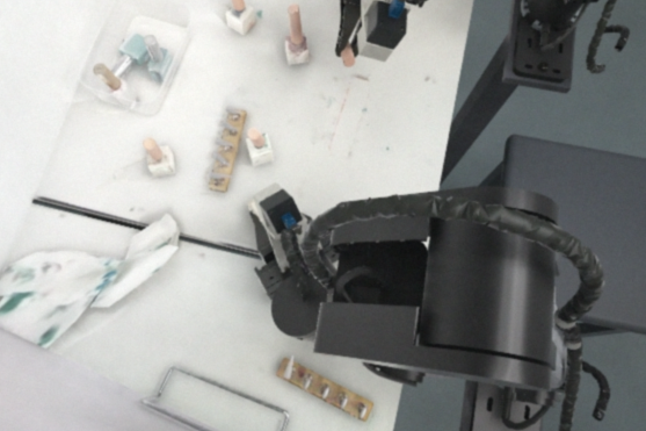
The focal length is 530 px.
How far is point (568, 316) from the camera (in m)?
0.292
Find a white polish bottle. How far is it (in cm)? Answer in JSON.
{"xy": [242, 21], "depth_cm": 70.4}
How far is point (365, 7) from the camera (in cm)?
50.6
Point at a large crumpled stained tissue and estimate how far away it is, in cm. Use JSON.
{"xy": [44, 288], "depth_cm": 62.7}
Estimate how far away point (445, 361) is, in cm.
24.2
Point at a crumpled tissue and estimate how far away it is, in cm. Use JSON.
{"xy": [155, 232], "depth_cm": 63.5}
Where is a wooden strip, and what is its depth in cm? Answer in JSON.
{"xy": [318, 381], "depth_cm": 59.9}
